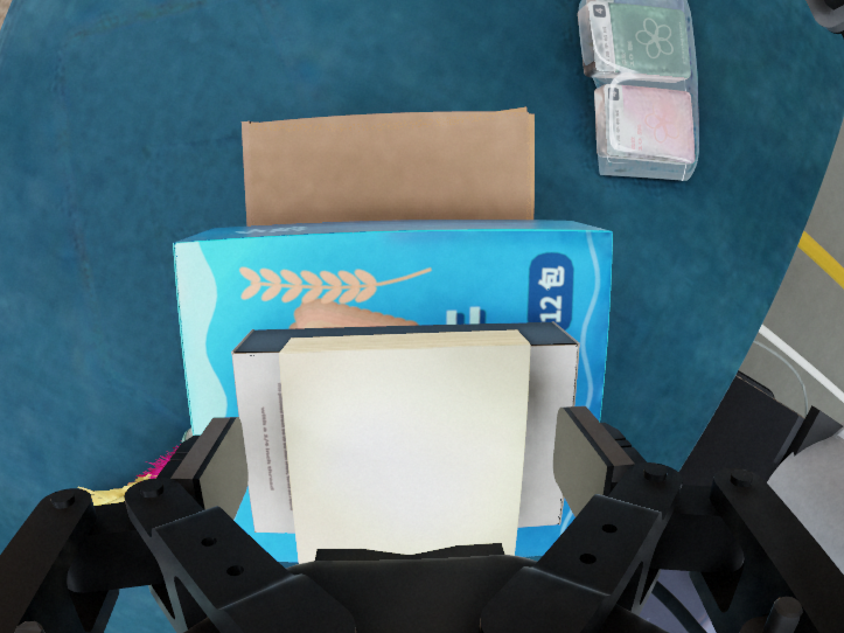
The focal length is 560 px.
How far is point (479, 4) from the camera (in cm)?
34.8
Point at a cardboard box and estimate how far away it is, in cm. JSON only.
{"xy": [475, 151], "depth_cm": 23.1}
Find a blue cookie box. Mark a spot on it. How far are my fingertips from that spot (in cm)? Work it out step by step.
Where the fingertips would meet: at (400, 437), depth ≈ 15.5 cm
Blue cookie box: at (316, 271), depth ≈ 19.6 cm
Ahead = object depth - fingertip depth = 19.6 - 15.5 = 4.1 cm
Right of the fingertips ≈ -2.7 cm
Down from the fingertips ≈ -5.2 cm
Straight-line distance = √(ahead² + right² + down²) = √(4.1² + (-2.7)² + (-5.2)²) = 7.2 cm
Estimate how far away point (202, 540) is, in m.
0.081
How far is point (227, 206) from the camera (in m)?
0.396
